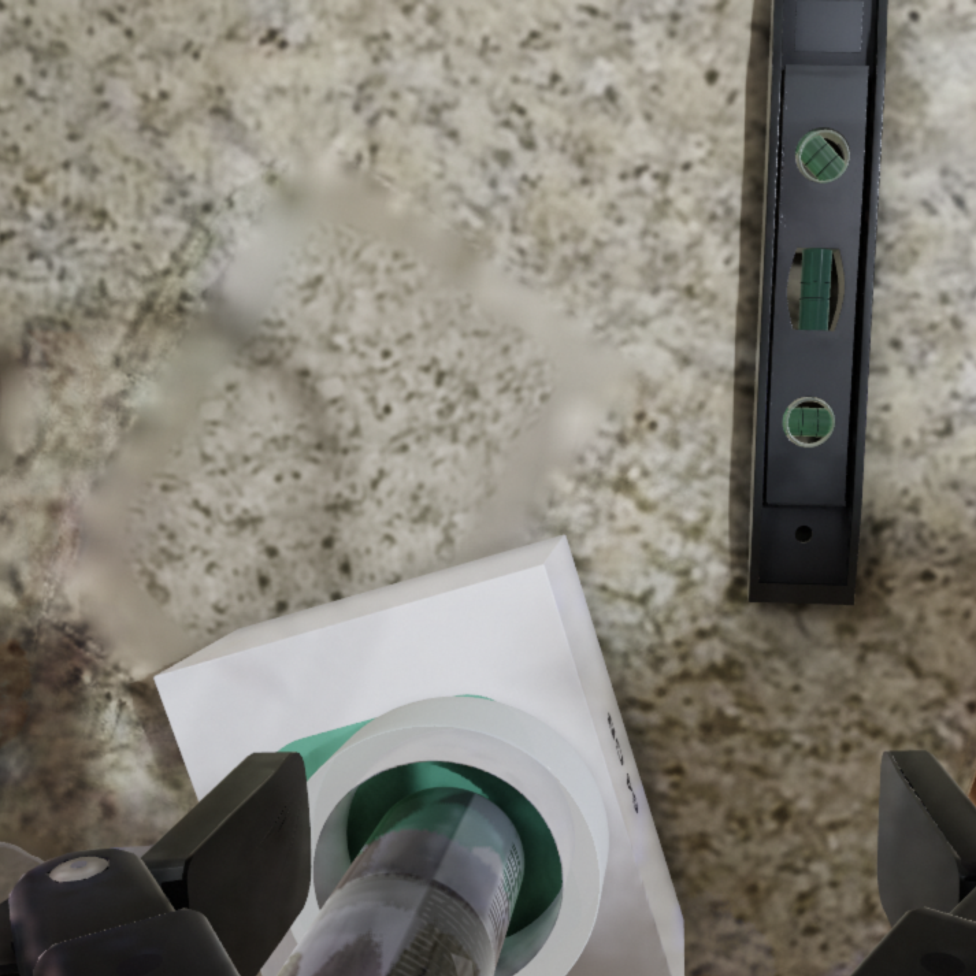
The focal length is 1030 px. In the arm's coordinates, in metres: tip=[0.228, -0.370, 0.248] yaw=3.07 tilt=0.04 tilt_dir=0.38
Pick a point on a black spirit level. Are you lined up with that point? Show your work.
Black spirit level: pixel (823, 60)
Where the gripper would land: (643, 540)
Gap right in the picture ≈ 0.064 m
Gap up in the picture ≈ 0.171 m
Picture right, in the arm's axes = (cos(yaw), sin(yaw)) = (cos(3.07), sin(3.07)) = (-0.997, 0.072)
Picture up, in the arm's axes = (-sin(yaw), cos(yaw)) = (-0.072, -0.997)
Move = gap right · picture right + gap up · picture up = 0.064 · (-0.997, 0.072) + 0.171 · (-0.072, -0.997) = (-0.076, -0.166) m
Target = tip + move = (0.228, -0.370) + (-0.076, -0.166) = (0.152, -0.536) m
Length of the move = √((-0.076)² + (-0.166)²) = 0.183 m
Lined up (within 0.02 m)? 0.183 ≥ 0.02, so no
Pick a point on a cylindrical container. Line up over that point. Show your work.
Cylindrical container: pixel (381, 924)
Where the gripper would land: (643, 540)
Gap right in the picture ≈ -0.059 m
Gap up in the picture ≈ -0.071 m
Picture right, in the arm's axes = (cos(yaw), sin(yaw)) = (cos(3.07), sin(3.07)) = (-0.997, 0.072)
Picture up, in the arm's axes = (-sin(yaw), cos(yaw)) = (-0.072, -0.997)
Move = gap right · picture right + gap up · picture up = -0.059 · (-0.997, 0.072) + (-0.071) · (-0.072, -0.997) = (0.064, 0.067) m
Target = tip + move = (0.228, -0.370) + (0.064, 0.067) = (0.292, -0.303) m
Length of the move = √(0.064² + 0.067²) = 0.093 m
Already lined up (within 0.02 m)? 0.093 ≥ 0.02, so no
